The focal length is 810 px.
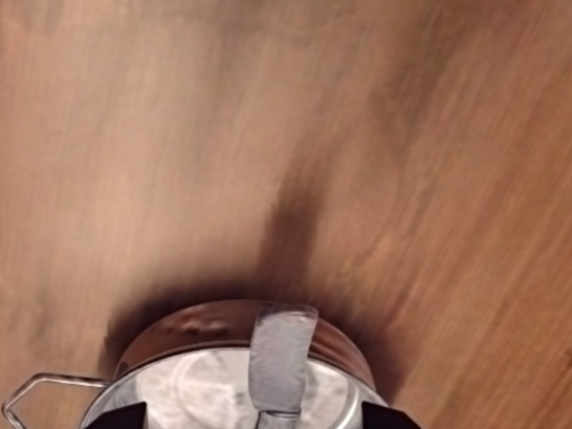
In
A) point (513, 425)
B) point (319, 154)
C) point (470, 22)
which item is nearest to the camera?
point (470, 22)

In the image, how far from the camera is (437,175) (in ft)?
0.738

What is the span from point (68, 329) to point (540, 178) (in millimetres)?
152

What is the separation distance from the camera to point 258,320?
198 millimetres

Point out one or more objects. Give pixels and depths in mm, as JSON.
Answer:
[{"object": "grey knife", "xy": [273, 341], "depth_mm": 206}]

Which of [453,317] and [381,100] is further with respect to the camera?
[453,317]

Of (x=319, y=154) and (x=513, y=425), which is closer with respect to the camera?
(x=319, y=154)

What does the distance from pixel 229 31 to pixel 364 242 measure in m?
0.077

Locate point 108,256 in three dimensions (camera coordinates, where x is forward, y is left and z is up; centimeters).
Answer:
(24.2, 5.3, -1.2)

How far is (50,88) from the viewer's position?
20.8cm

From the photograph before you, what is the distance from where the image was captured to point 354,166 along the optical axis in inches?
8.77

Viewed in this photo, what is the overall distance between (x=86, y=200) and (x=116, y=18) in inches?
2.27

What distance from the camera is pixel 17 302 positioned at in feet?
0.828

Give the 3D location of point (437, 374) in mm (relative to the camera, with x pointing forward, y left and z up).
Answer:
(273, -50, -53)

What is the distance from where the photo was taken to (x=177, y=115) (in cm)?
21.3

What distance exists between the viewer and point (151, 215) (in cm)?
23.3

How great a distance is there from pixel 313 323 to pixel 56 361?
0.366ft

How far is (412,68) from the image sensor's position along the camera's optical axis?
20.5 centimetres
